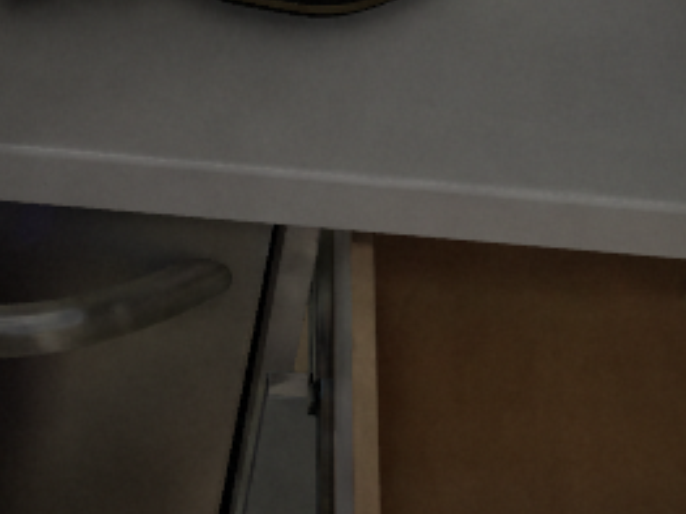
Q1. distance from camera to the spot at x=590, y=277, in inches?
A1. The camera is 36.5 inches from the spot at x=590, y=277.

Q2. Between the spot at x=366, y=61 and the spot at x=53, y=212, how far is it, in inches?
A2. It's about 6.6 inches.

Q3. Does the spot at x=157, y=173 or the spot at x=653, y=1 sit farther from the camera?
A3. The spot at x=653, y=1.

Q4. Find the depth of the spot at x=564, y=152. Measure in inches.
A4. The depth is 29.7 inches.

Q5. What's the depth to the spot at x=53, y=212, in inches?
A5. Somewhere near 29.8 inches.

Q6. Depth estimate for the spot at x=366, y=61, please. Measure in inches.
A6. About 30.5 inches.

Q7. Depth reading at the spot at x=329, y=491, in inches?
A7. Looks like 30.4 inches.

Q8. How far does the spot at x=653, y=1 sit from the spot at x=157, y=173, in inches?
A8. Roughly 11.4 inches.

